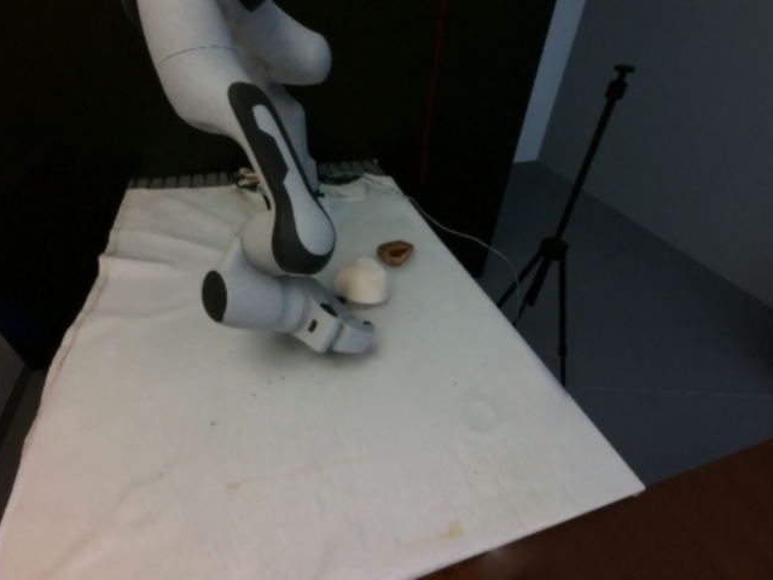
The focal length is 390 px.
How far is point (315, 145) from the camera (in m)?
1.340
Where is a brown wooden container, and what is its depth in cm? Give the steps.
Location: (395, 262)
Edges: (376, 253), (411, 253)
Span in the image = 411 - 376 = 35 px
Physical span ≈ 8.2 cm
Depth = focal length * physical span / span in the image = 390 * 8.2 / 35 = 91.4 cm
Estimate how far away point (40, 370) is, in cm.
156.2
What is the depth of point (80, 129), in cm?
110.8
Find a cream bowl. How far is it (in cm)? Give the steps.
Location: (362, 284)
Edges: (334, 280), (388, 280)
Span in the image = 388 - 334 = 54 px
Physical span ≈ 11.0 cm
Depth = focal length * physical span / span in the image = 390 * 11.0 / 54 = 79.4 cm
